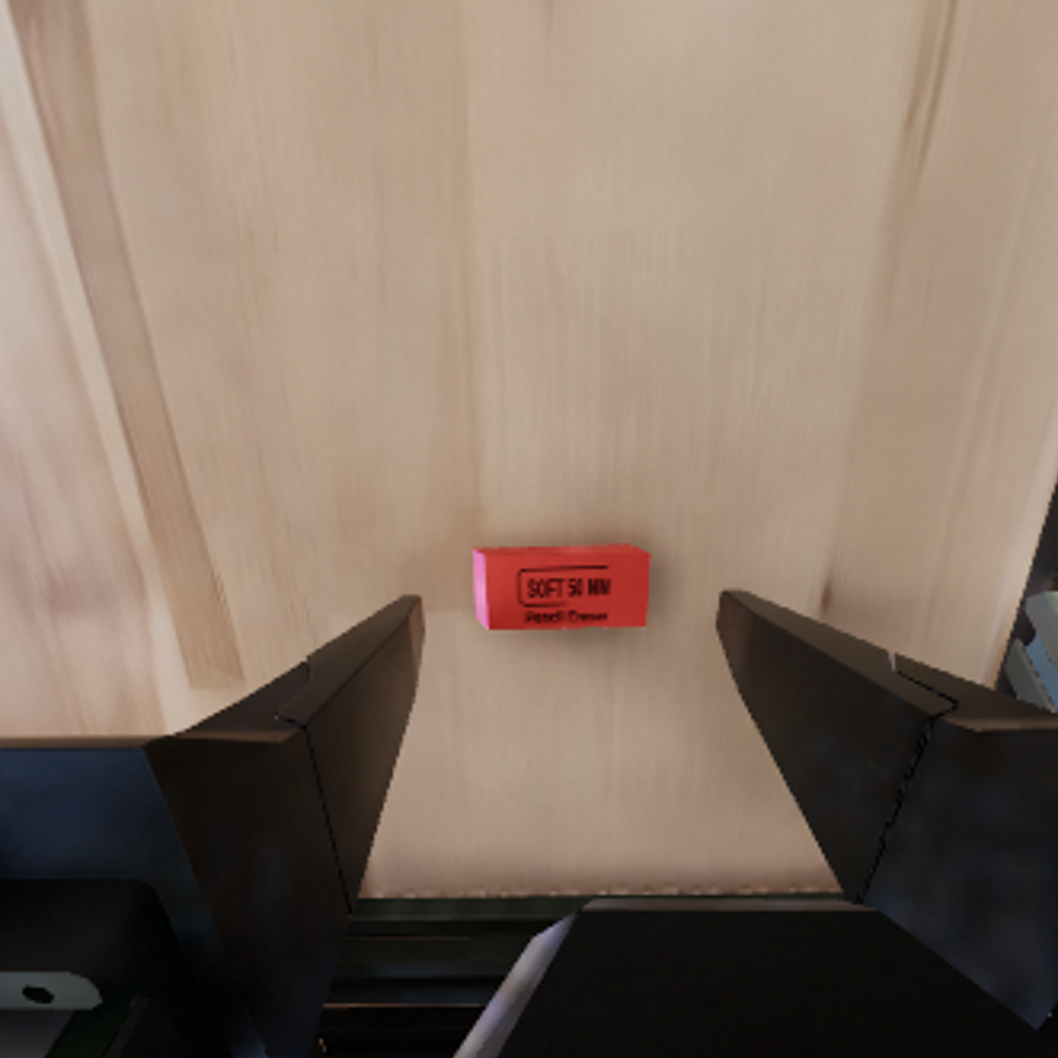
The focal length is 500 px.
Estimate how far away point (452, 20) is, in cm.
9.6
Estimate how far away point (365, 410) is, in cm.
11.9
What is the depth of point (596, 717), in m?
0.144
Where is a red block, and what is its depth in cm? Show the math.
Position in the image: (605, 599)
Edges: (476, 589), (648, 585)
Span in the image = √((648 - 476)² + (589 - 585)²) = 172 px
Actual span ≈ 4.3 cm
Depth = focal length · actual span / span in the image = 500 · 4.3 / 172 = 12.5 cm
